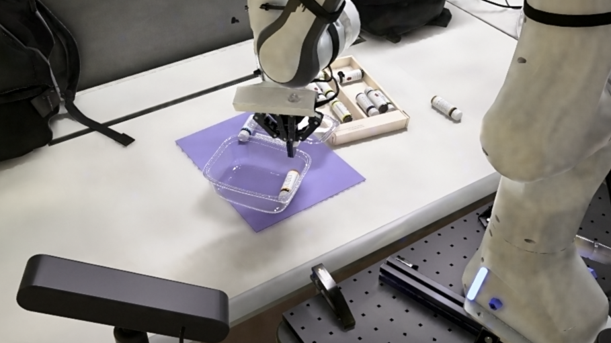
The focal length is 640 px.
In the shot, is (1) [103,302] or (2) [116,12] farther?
(2) [116,12]

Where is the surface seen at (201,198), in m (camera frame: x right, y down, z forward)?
(-0.201, 0.052, 1.231)

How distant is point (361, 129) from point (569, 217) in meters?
0.602

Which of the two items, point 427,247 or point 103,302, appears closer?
point 103,302

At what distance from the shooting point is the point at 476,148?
4.487 feet

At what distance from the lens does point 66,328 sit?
100.0cm

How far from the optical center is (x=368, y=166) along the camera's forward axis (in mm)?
1314

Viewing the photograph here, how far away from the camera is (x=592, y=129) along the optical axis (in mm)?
700

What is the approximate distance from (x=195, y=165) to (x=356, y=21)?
50.9 cm

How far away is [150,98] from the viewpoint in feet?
4.854

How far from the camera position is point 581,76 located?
67.4 centimetres

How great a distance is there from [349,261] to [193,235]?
11.20 inches

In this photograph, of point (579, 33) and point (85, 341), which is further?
point (85, 341)

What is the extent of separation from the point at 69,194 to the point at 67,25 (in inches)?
16.46

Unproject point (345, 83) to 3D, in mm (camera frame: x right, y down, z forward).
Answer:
(96, -212, 1540)

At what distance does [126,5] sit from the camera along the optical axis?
1455 millimetres

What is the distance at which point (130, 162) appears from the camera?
4.287 feet

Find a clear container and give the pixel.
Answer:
[256, 183]
